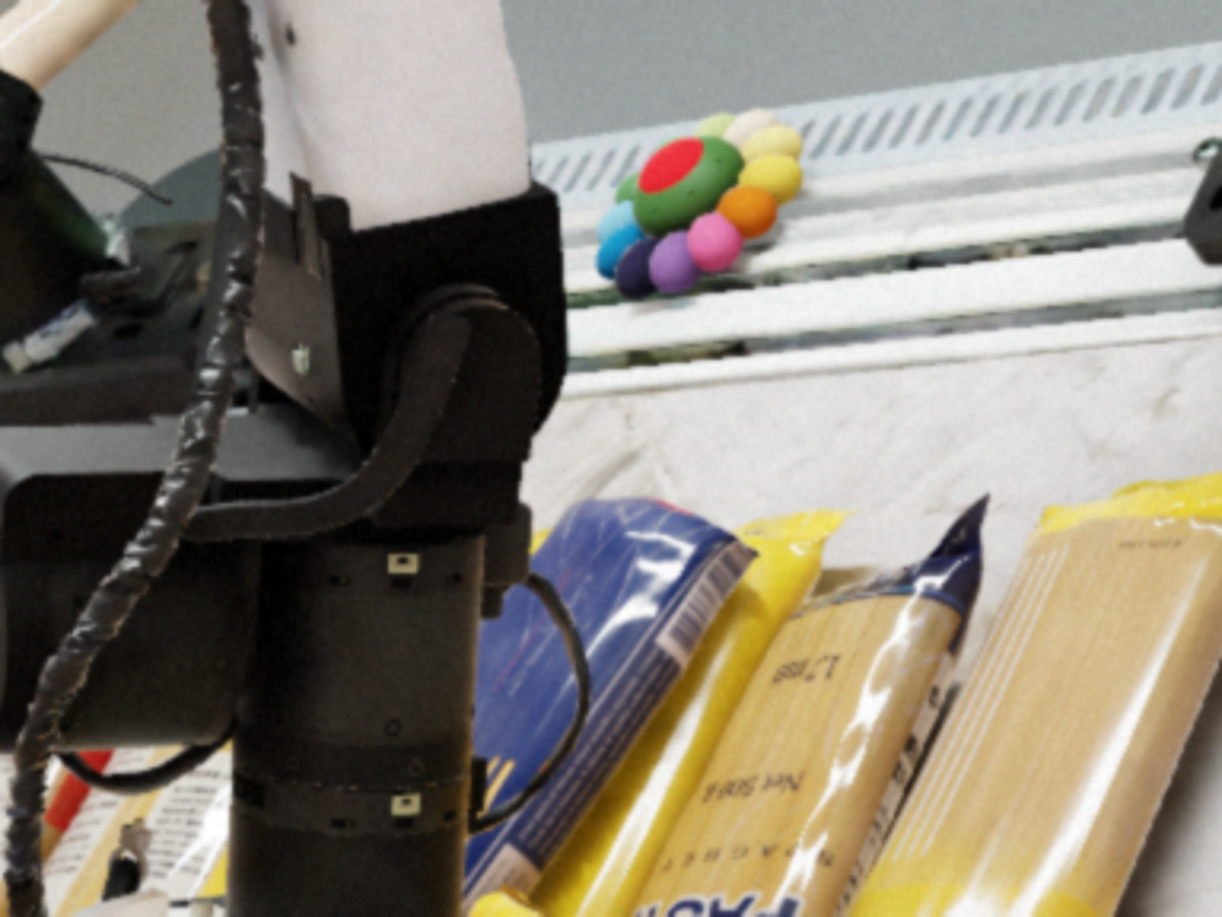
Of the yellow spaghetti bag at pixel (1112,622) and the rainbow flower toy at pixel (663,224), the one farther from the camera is the rainbow flower toy.
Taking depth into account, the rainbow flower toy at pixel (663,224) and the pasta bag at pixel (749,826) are 12.3 inches apart.
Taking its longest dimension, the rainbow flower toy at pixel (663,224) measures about 3.0 inches.
